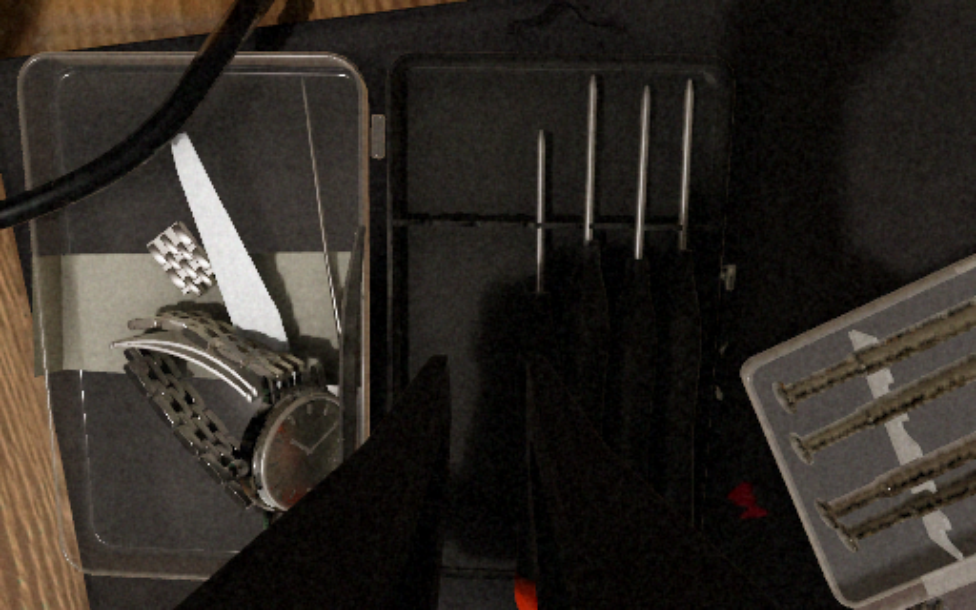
Along where the gripper points, the separation between its tips and the orange capped screwdriver located at (586,370) is 0.6 in.
The along-axis distance from the fingertips to the black power cable located at (172,107) works out to 1.6 in.
The lateral correction needed for the black power cable located at (172,107) is to the left.
Taken left-right from the claw, the tapered metal strip located at (222,239) is located 2.4 in to the left.
Distance from the claw tips to the silver watch band segment located at (185,269) is estimated at 3.1 in.
Lining my fingers up with the orange capped screwdriver located at (586,370) takes a sideways move of 0.8 in to the right.
